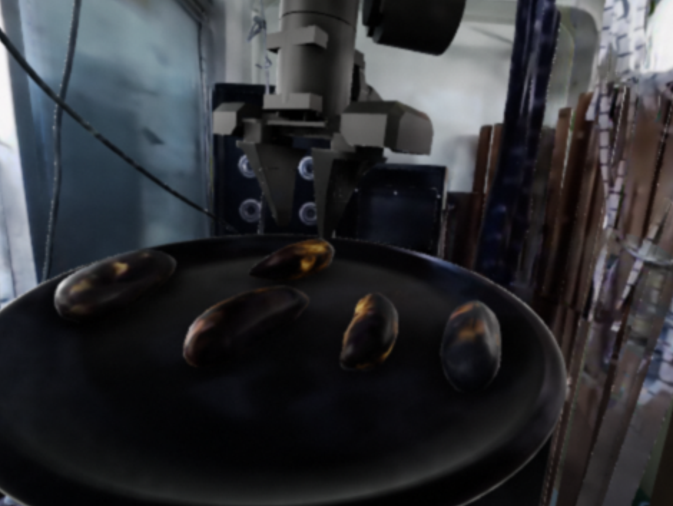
For this image, determine the depth of the spot at x=9, y=465. (in centimetres)
9.0
For this image, determine the depth of the curved elongated food at pixel x=358, y=353. (in centimetres)
15.0
For this image, determine the depth of the speckled elongated food at pixel x=298, y=267. (in centimetres)
26.3
For this image, determine the depth of the elongated blotchy food at pixel x=471, y=340. (in centimetres)
14.9
For this image, determine the depth of the elongated brown food at pixel x=229, y=317. (in centimetres)
15.8
For this image, determine the depth of the spot at x=556, y=354. (in centimetres)
15.3
In three-dimensional space, how far apart are the spot at x=302, y=314 and the elongated blotchy food at pixel x=471, y=340? (in centimetres)
10.6
